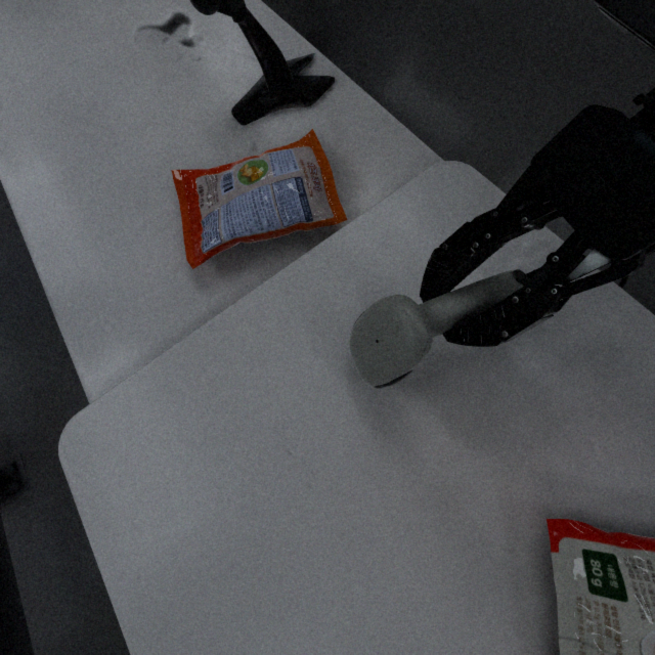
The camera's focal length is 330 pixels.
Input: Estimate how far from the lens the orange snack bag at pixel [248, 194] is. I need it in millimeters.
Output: 421 mm.
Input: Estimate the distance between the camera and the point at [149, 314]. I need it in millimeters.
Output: 461 mm.
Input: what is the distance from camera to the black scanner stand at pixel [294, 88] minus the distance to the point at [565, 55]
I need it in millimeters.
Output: -896 mm.
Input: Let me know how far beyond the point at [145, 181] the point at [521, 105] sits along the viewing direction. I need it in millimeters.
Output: 838 mm.
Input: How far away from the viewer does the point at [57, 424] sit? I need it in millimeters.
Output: 1194 mm.
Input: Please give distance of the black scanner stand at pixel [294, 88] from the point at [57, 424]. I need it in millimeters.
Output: 1351 mm.
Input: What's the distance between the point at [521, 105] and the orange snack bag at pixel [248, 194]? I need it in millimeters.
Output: 1522 mm.
